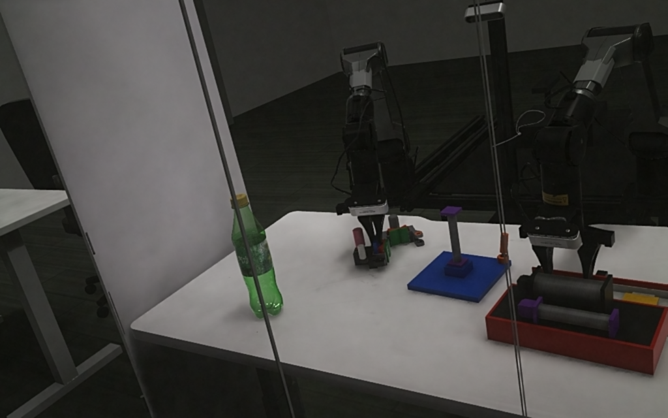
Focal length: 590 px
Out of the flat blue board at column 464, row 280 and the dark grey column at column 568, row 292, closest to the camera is the dark grey column.
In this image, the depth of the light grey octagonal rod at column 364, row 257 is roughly 4.0 feet.
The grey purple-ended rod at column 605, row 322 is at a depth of 2.7 feet.
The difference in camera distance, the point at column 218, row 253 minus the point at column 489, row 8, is 0.7 feet.
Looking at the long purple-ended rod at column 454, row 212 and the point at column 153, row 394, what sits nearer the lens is the long purple-ended rod at column 454, row 212.
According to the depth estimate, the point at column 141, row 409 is 7.2 feet from the camera.
